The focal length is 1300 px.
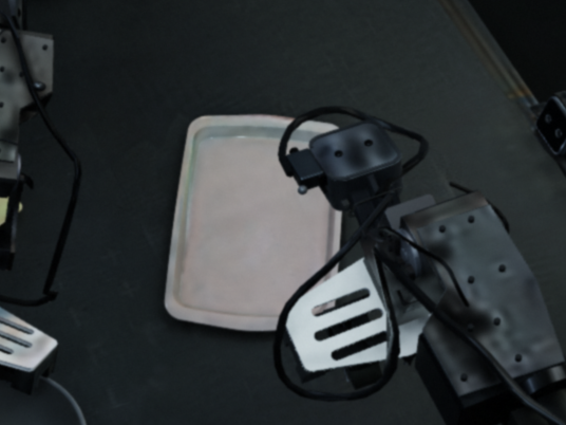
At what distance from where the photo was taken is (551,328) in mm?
622

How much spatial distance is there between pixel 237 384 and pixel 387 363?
0.397 metres

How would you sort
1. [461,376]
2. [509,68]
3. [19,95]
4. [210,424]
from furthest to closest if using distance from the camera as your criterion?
[509,68], [210,424], [19,95], [461,376]

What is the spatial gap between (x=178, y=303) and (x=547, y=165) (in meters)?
0.372

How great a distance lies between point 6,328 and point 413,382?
1.205ft

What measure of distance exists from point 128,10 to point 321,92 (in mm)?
221

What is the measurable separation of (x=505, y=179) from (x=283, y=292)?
0.239m

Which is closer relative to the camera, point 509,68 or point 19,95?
point 19,95

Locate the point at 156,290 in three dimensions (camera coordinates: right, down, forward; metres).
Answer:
(-0.112, 0.069, 1.151)

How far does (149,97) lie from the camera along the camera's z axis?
1.262 meters

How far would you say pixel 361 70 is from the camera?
4.201ft

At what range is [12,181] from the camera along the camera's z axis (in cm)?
84.8

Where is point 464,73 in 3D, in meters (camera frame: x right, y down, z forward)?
(0.178, -0.136, 1.279)

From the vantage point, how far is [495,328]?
62.3 cm

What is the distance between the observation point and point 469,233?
655 mm

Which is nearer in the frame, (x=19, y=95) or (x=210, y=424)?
(x=19, y=95)

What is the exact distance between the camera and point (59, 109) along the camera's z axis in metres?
1.254

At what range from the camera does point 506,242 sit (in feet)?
2.137

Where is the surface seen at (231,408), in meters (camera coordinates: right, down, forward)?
(-0.043, 0.164, 1.092)

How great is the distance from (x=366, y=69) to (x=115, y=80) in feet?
0.810

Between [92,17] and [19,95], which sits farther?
[92,17]

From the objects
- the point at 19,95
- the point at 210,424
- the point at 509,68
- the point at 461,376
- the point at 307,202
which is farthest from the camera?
the point at 509,68

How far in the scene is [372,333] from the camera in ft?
2.535
